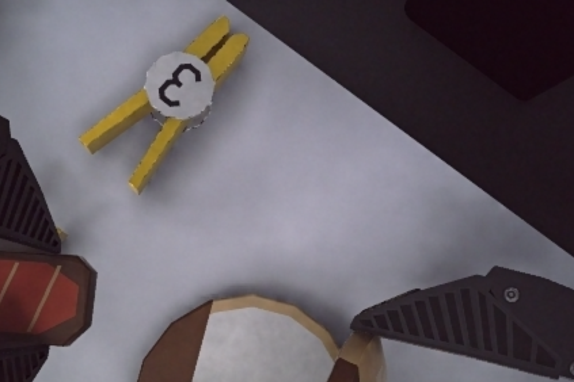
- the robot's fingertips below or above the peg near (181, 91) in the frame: below
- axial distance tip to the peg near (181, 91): 4.5 cm
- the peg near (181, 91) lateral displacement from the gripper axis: right: 4.1 cm
